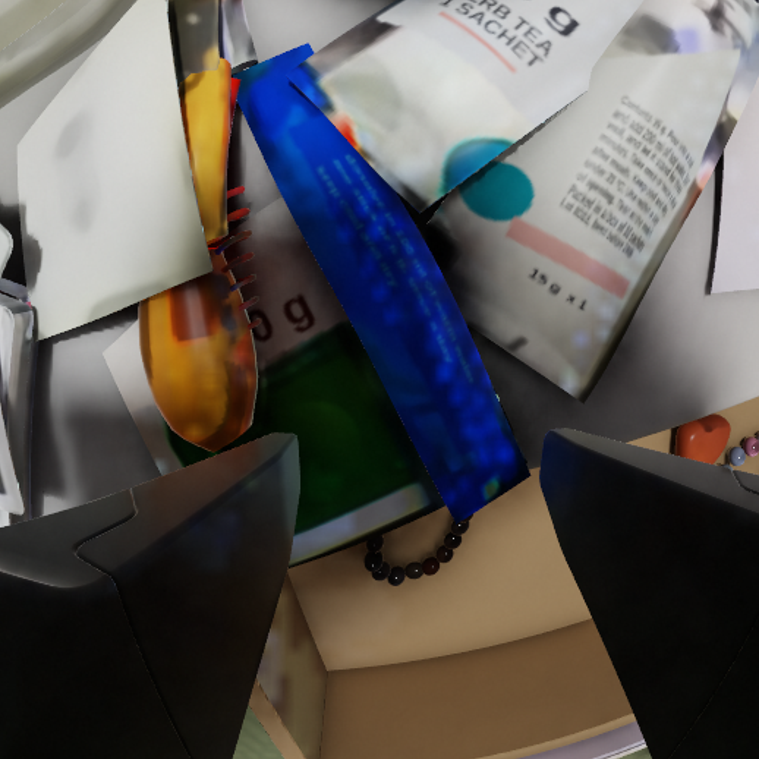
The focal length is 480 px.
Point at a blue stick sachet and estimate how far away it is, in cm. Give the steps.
Pixel: (465, 400)
Edge pixels: (340, 302), (431, 253)
Size in pixels = sqrt((431 - 340)^2 + (302 - 253)^2) = 103 px
True size ≈ 2.0 cm
Distance from the camera = focal length * true size / size in pixels = 480 * 2.0 / 103 = 9.3 cm
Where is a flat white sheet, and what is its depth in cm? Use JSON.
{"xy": [78, 255], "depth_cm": 9.1}
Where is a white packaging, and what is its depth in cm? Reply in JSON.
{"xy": [567, 230], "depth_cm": 8.9}
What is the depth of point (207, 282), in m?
0.090
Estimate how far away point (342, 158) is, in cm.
9.0
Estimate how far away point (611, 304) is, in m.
0.095
